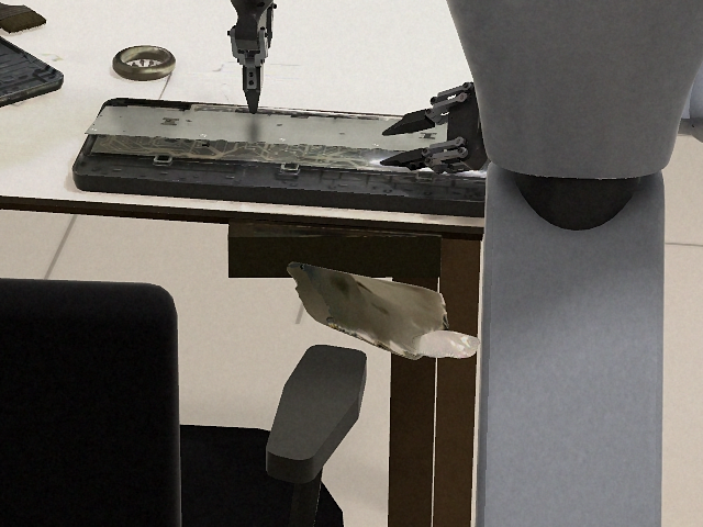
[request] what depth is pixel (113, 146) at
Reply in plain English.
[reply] Its depth is about 3.00 m.
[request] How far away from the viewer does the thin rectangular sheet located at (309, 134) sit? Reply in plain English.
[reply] 2.99 m from the camera.
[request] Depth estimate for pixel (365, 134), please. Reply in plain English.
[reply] Estimated at 3.00 m.
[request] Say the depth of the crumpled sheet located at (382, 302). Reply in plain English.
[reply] Maybe 2.87 m.
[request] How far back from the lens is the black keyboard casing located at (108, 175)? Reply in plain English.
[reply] Roughly 2.95 m.
